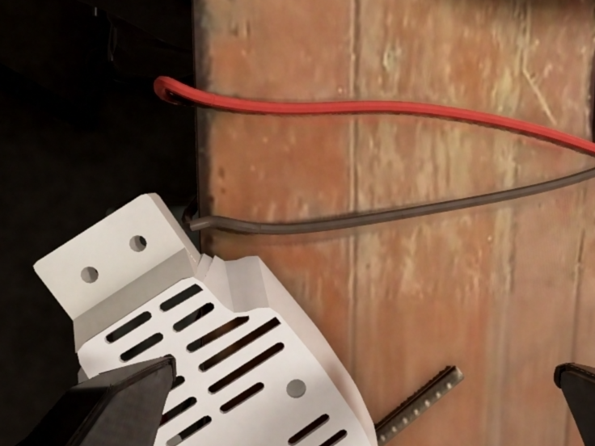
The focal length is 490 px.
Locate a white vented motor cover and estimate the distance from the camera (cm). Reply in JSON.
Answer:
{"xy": [242, 434], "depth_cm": 14.5}

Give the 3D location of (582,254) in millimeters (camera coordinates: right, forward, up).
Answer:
(112, 185, -12)

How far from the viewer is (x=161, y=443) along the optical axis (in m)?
0.14

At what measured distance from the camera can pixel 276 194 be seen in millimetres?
165

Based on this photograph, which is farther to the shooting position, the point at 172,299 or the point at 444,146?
the point at 172,299

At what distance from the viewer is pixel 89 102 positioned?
807 mm

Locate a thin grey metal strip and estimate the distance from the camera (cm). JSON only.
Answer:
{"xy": [428, 397], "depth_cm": 17.6}

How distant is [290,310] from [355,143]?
6.1 cm

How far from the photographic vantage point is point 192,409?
14.3cm

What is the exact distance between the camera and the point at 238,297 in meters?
0.15

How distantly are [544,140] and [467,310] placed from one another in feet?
0.23

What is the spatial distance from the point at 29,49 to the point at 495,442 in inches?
33.63

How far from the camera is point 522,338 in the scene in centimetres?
18.6

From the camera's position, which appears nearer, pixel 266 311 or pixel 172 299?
pixel 266 311

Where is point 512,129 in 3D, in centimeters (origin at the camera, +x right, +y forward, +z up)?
(7.8, 17.1, 3.4)

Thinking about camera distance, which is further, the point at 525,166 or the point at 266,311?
the point at 525,166

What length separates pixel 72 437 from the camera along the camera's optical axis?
0.218ft

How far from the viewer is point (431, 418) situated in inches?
7.27

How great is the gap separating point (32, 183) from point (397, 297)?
0.79m
